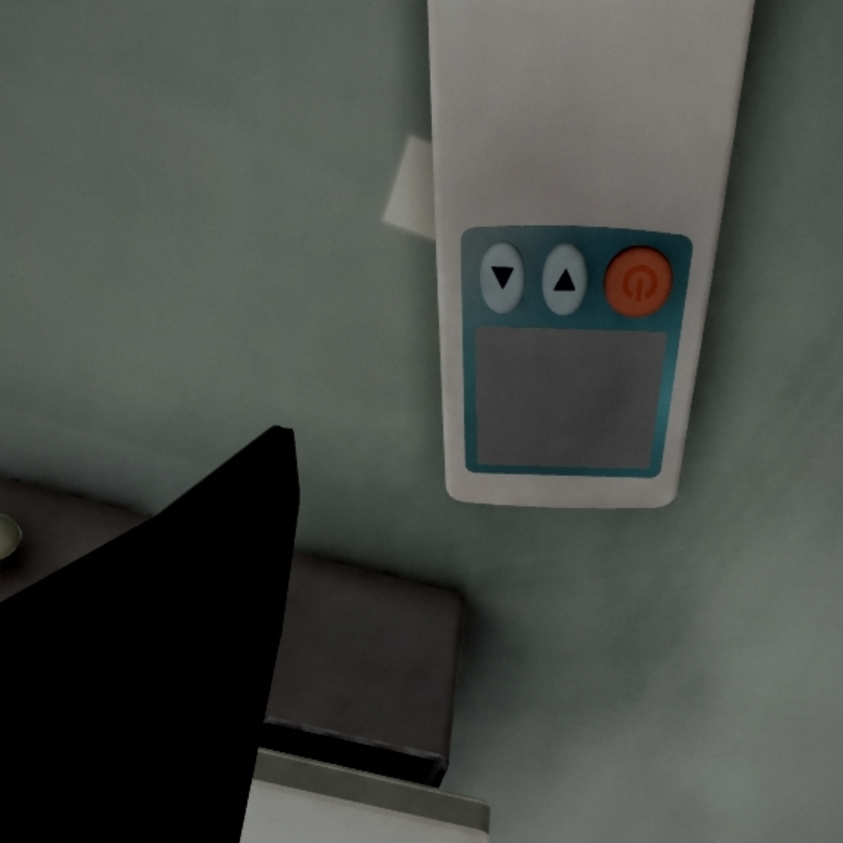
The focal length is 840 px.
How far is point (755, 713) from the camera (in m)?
0.285
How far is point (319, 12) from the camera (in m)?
0.164
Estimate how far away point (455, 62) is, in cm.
15.0
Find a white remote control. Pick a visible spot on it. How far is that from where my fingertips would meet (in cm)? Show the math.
Where the fingertips would meet: at (588, 514), depth ~ 12.1 cm
White remote control: at (612, 201), depth ~ 16.4 cm
Forward = object depth - fingertip depth = 16.4 - 12.1 = 4.3 cm
Right of the fingertips ~ 0.7 cm
Down from the fingertips ~ -5.7 cm
Total distance = sqrt(forward**2 + right**2 + down**2) = sqrt(4.3**2 + 0.7**2 + (-5.7)**2) = 7.2 cm
